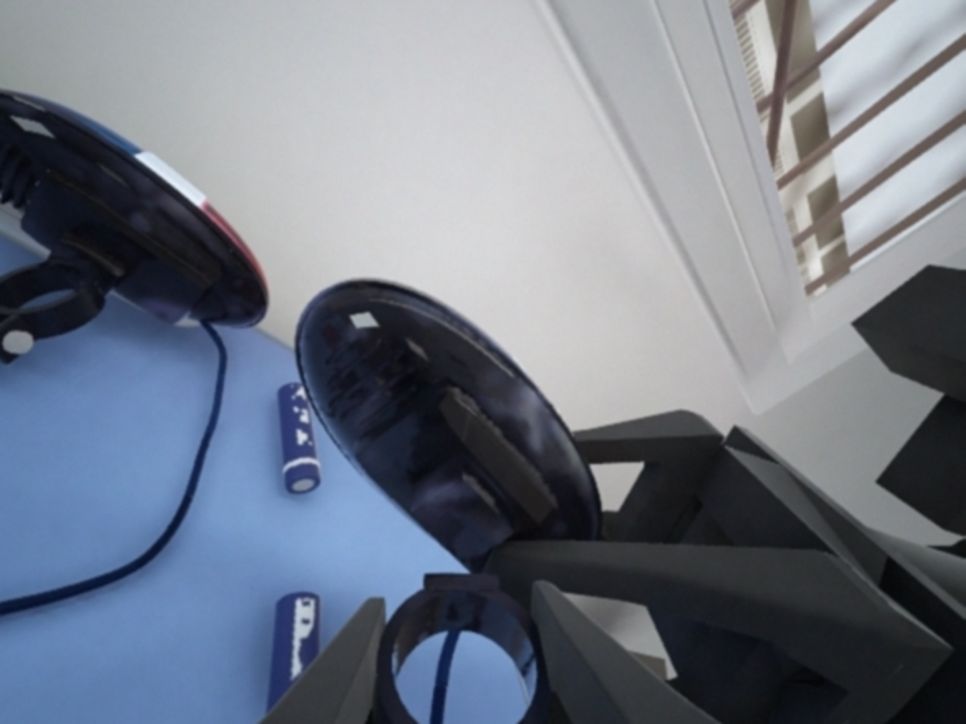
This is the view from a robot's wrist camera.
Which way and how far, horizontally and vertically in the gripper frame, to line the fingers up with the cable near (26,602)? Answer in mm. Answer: 92 millimetres to the left / 10 millimetres down
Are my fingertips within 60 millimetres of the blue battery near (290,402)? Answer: no
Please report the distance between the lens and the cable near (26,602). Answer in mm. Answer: 94 millimetres
